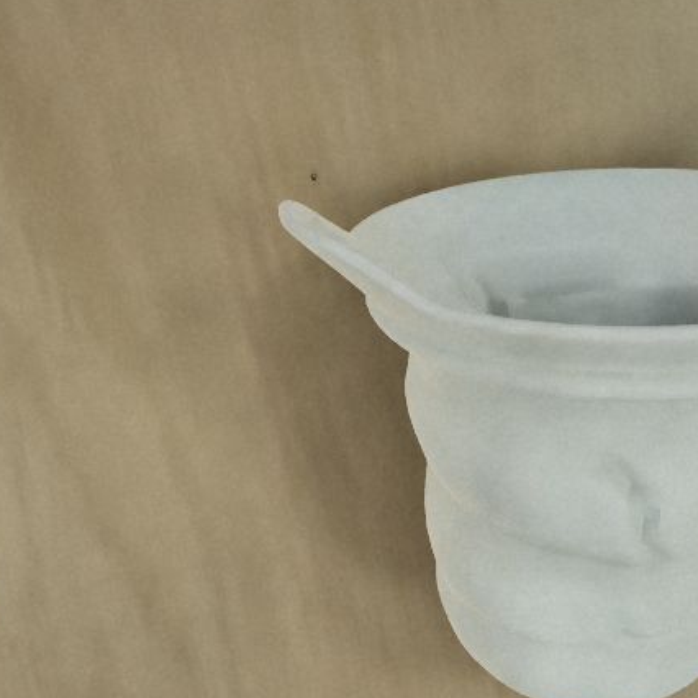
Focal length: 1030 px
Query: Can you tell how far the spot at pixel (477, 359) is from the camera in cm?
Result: 12.7 cm
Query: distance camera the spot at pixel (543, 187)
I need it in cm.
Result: 18.2 cm
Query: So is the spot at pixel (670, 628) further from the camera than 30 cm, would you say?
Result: No
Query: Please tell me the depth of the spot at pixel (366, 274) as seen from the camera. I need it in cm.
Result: 12.4 cm
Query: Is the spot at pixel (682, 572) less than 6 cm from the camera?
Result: No
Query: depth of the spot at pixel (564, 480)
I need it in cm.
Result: 13.1 cm
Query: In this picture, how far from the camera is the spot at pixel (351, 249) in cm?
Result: 12.4 cm
